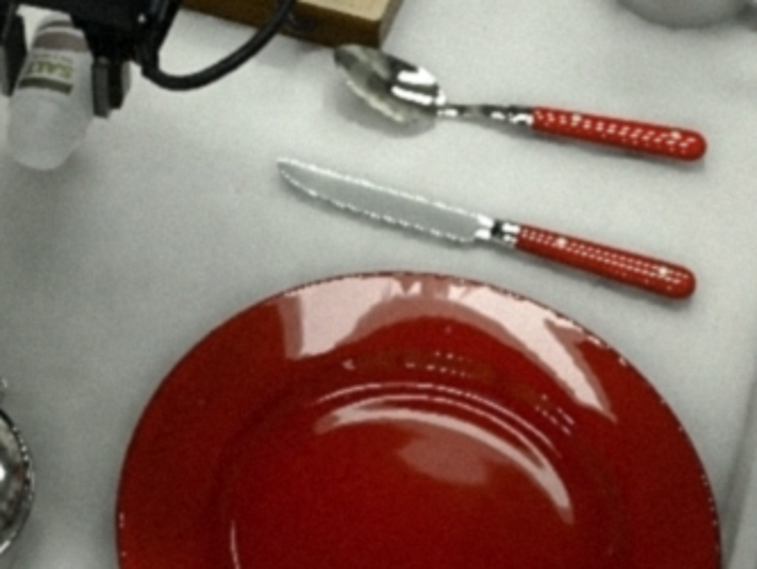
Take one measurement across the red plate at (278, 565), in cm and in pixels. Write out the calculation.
Physical size ≈ 25.6 cm
Edge pixels: (115, 539), (720, 539)
Size in the image = 720 - 115 = 605 px
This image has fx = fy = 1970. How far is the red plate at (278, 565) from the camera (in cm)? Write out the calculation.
Distance = focal length * physical size / size in the image = 1970 * 25.6 / 605 = 83.4 cm
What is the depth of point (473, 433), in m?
0.886
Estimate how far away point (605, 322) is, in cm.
93.2
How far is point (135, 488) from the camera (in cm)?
83.6
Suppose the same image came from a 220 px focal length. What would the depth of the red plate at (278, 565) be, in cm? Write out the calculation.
Distance = focal length * physical size / size in the image = 220 * 25.6 / 605 = 9.3 cm
